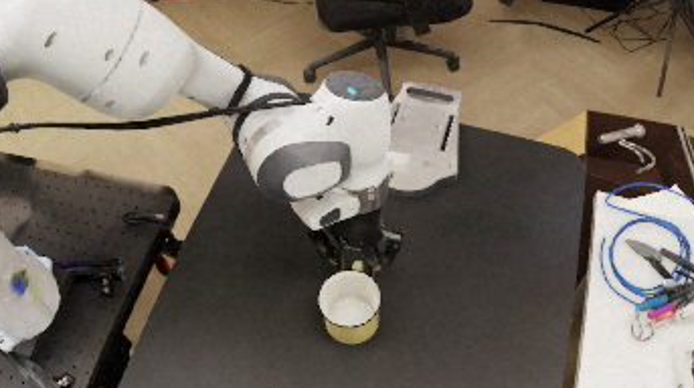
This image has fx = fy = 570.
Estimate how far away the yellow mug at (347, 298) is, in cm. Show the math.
True size: about 11.0 cm
Edge pixels: (333, 274), (370, 336)
Size in pixels = sqrt((370 - 333)^2 + (336 - 274)^2) = 72 px
Depth = focal length * true size / size in pixels = 570 * 11.0 / 72 = 87.1 cm
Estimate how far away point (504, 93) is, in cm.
224.2
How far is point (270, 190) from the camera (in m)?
0.629
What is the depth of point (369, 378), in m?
0.869
